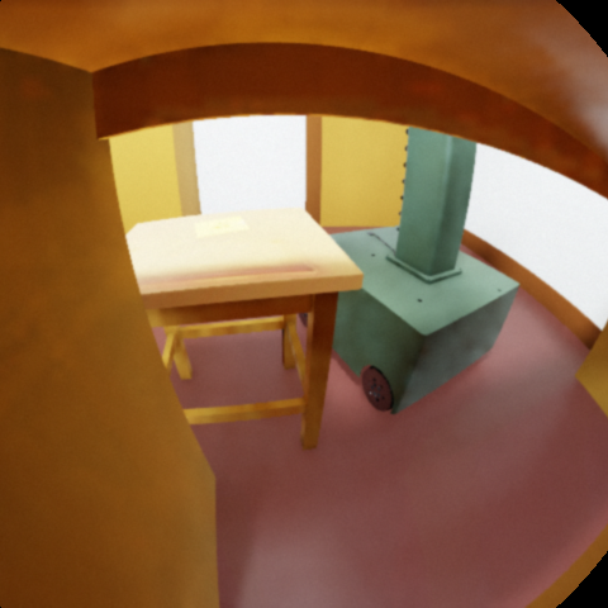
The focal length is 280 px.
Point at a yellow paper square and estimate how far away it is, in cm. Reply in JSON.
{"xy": [202, 229], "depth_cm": 52.1}
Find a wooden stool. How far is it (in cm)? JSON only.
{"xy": [259, 272], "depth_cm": 36.0}
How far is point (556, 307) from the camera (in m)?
1.007
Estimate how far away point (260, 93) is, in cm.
18.2
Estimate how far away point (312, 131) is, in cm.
168.9
